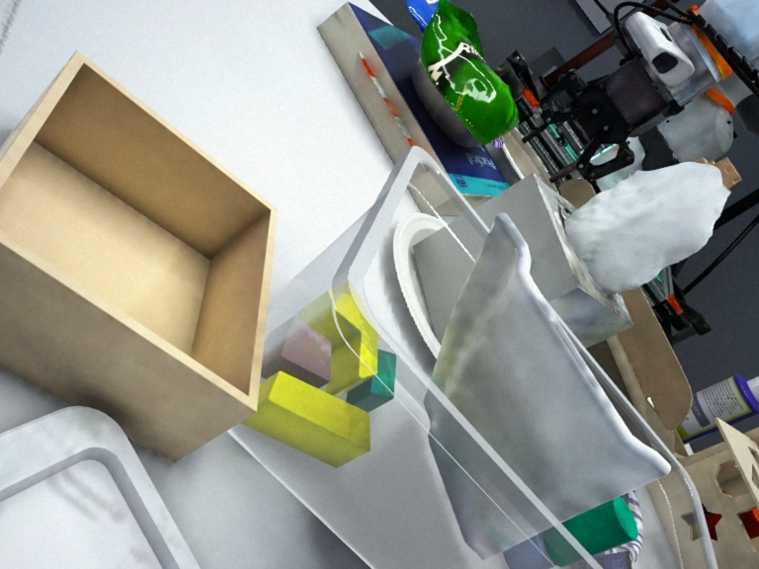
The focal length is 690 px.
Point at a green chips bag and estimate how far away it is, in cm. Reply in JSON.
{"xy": [482, 103], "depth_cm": 68.6}
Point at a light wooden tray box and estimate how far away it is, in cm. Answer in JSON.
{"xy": [81, 224], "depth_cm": 34.9}
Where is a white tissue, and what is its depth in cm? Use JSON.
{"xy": [611, 230], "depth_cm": 55.8}
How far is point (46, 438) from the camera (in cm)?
26.4
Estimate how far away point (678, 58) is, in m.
0.77
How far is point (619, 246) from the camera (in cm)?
55.8
